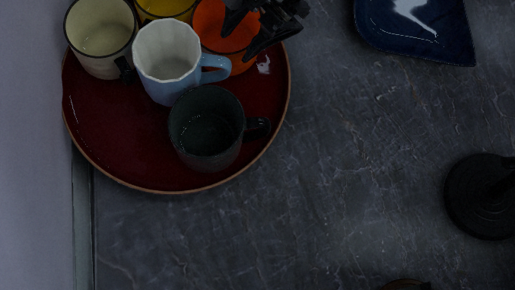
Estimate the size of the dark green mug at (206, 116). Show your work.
True size: about 10.5 cm
Opposite edges: (185, 91), (238, 155)
Size in the image = sqrt((238 - 185)^2 + (155 - 91)^2) = 83 px
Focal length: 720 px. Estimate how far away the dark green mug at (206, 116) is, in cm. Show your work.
Distance from the camera = focal length * true size / size in the image = 720 * 10.5 / 83 = 91.1 cm
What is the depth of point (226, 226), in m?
0.91
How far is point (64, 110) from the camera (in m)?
0.93
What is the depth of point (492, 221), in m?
0.89
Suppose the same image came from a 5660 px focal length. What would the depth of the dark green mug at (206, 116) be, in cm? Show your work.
Distance from the camera = focal length * true size / size in the image = 5660 * 10.5 / 83 = 716.0 cm
